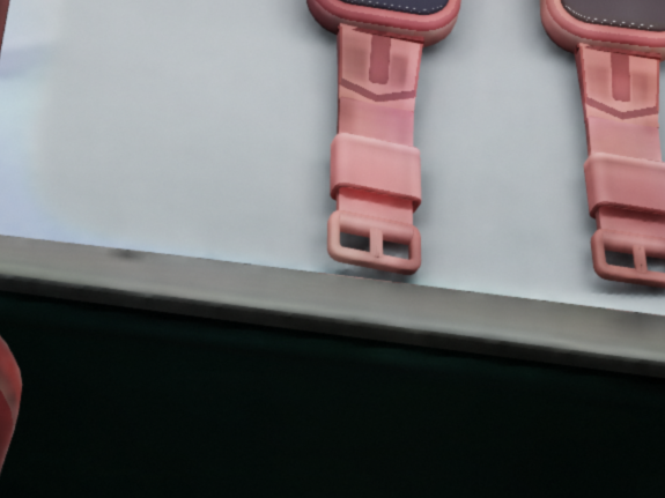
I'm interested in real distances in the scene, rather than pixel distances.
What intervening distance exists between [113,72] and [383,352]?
0.376 ft

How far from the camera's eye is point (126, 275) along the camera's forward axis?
474 millimetres

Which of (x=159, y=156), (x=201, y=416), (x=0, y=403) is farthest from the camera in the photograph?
(x=159, y=156)

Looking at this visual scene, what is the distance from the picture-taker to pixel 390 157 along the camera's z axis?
0.511 m

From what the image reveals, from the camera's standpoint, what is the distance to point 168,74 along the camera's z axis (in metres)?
0.529

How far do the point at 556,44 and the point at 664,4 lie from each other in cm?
3.3

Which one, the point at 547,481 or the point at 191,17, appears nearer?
the point at 547,481

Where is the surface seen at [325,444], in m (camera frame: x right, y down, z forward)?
(-0.002, 0.048, 0.464)

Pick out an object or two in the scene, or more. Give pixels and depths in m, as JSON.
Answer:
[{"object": "grey strip", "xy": [331, 314], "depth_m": 0.477}]

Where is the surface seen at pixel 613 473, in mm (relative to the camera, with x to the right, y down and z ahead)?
(70, 56, 471)

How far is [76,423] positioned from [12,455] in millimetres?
17

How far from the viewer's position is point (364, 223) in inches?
19.73

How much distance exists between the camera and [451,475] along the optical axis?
1.523 feet

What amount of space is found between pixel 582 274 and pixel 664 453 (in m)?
0.060

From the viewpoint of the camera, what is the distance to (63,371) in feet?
1.523

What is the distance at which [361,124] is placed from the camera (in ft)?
1.705

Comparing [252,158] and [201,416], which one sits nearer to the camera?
[201,416]

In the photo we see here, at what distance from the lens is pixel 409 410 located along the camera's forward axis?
1.550 ft
